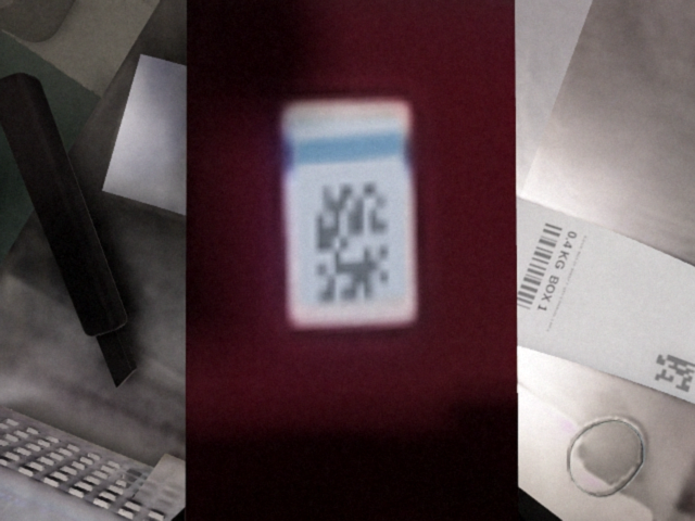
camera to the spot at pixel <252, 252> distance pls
79 mm
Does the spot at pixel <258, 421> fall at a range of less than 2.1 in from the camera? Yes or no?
no
